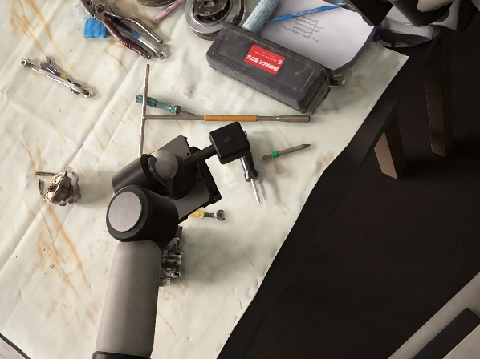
Could a parallel gripper set to 0.1 m close around the black tool case at (276, 68)? -> Yes
Please compute the straight-line distance between the light blue printed roll at (262, 16) and the ring spanner at (145, 42). Answer in meters. -> 0.24
Find the depth of the ring spanner at (145, 42). Answer in meters. -> 1.34
When you look at this photo, can you tell me which of the two, the dark red pliers at (96, 11) or the black screwdriver at (251, 175), is positioned farther away from the camera that took it? -> dark red pliers
